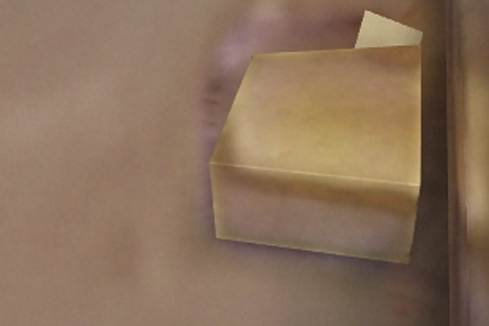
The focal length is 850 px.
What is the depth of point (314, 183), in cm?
18.0
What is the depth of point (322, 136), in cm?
18.7
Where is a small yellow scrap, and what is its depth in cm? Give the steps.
Position in the image: (319, 175)
Endpoints: (211, 154), (420, 154)
Span in the image = 420 - 211 = 209 px
Physical span ≈ 4.4 cm
Distance = focal length · physical span / span in the image = 850 · 4.4 / 209 = 17.9 cm
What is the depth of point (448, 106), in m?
0.214
